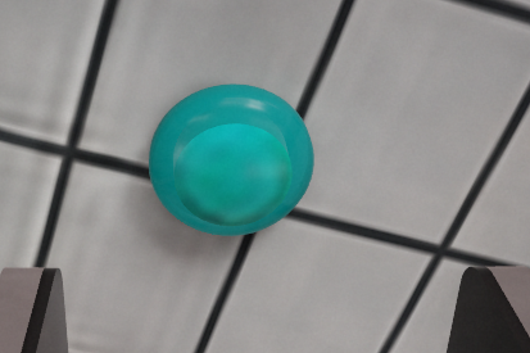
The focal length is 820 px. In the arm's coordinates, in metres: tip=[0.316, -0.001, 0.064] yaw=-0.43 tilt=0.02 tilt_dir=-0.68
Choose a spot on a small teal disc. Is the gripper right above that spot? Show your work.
Small teal disc: at (243, 132)
Going straight down, the gripper lands at: (237, 181)
Gap right in the image ≈ 0.000 m
Gap up in the image ≈ 0.009 m
Image right, in the arm's axes = (cos(yaw), sin(yaw)) = (cos(-0.43), sin(-0.43)) = (0.909, -0.417)
Image up, in the arm's axes = (-sin(yaw), cos(yaw)) = (0.417, 0.909)
Move = gap right * image right + gap up * image up = 0.000 * (0.909, -0.417) + 0.009 * (0.417, 0.909) = (0.004, 0.008) m
Target = tip + move = (0.316, -0.001) + (0.004, 0.008) = (0.320, 0.007) m
Distance to move = sqrt(0.004^2 + 0.008^2) = 0.009 m
Lined up (within 0.02 m)? 0.009 < 0.02, so yes
